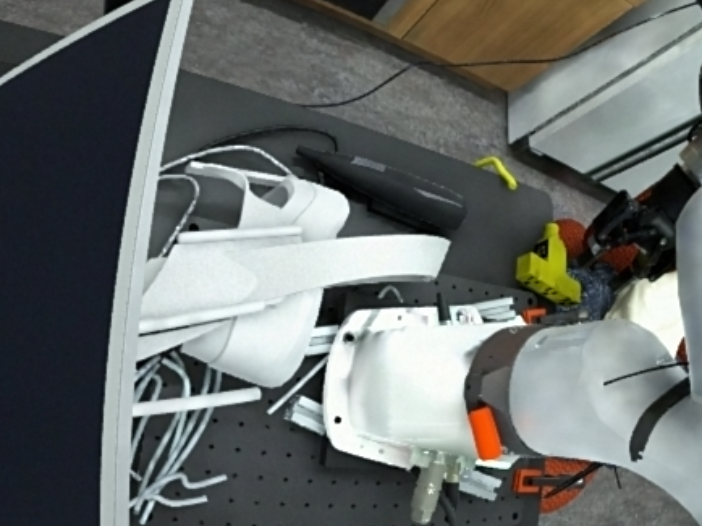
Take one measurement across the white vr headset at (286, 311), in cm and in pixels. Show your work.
True size ≈ 17.8 cm
Endpoints: (272, 386), (311, 183)
Apparent size = sqrt((311 - 272)^2 + (386 - 183)^2) = 207 px
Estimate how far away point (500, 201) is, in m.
0.67
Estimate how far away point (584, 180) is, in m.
1.78
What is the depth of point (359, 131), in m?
0.61
